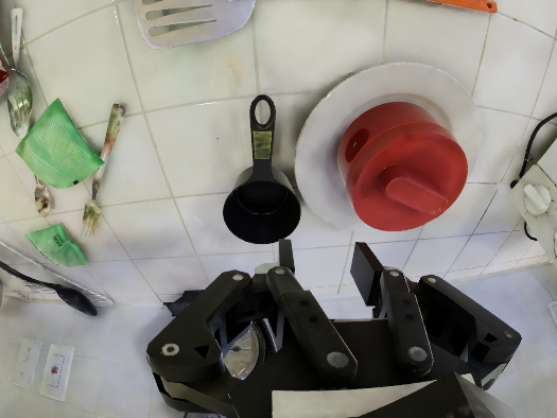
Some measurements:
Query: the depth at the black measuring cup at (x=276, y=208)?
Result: Close to 13.3 inches.
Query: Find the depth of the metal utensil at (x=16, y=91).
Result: 7.3 inches from the camera.
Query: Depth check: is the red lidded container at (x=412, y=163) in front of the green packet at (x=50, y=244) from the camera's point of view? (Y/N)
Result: Y
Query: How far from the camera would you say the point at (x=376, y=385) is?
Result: 2.5 inches or so.
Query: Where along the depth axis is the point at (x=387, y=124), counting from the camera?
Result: It's roughly 8.6 inches from the lens.
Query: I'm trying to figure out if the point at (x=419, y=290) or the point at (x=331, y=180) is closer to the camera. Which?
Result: The point at (x=419, y=290), by the look of it.
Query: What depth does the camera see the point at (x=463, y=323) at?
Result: Roughly 3.7 inches.
